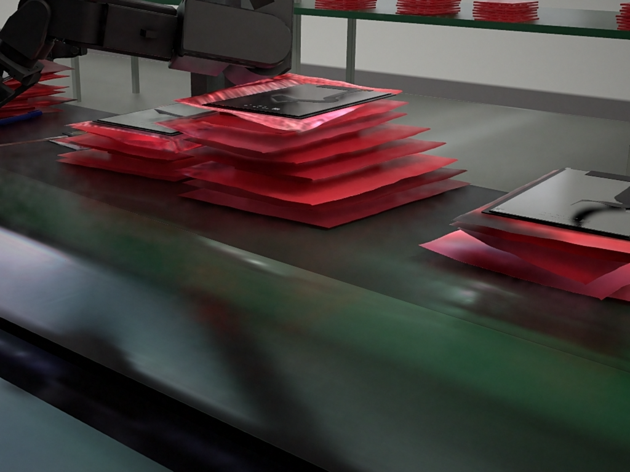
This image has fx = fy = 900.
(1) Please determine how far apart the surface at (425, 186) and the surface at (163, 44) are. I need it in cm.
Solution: 44.5
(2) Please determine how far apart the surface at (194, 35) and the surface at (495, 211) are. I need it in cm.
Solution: 61.2
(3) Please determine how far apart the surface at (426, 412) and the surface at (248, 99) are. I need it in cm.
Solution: 60.0
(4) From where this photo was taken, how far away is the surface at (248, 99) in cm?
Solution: 111.3
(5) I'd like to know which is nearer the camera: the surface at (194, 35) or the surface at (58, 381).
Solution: surface at (58, 381)
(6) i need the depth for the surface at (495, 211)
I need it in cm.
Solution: 85.3
